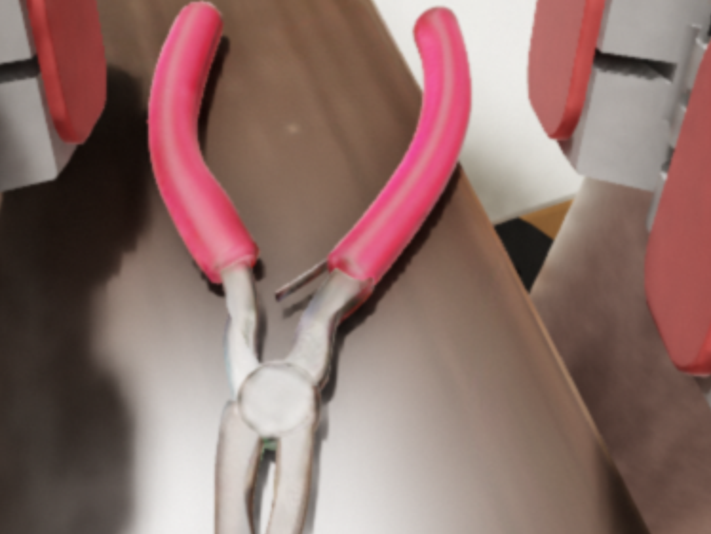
I need the actual distance from the red handled pliers near column 288, row 411 to point column 459, row 487, not the on-screen one.
Approximately 2.9 cm.
I need the actual distance from point column 540, row 18 to point column 282, row 432, not the on-screen one.
Approximately 8.3 cm.
I need the actual distance from point column 132, row 339 to point column 177, row 160, not the on-screen one.
Approximately 3.3 cm.
I need the actual distance from point column 158, row 255 to point column 691, row 122, not the on-screen one.
Approximately 9.2 cm.
In this picture, how far from the camera is point column 540, row 18?
Approximately 13.3 cm.
closest to cam between the red handled pliers near column 288, row 411 and point column 177, row 160?
The red handled pliers near column 288, row 411.
what depth is point column 158, row 255 at
Approximately 13.6 cm.
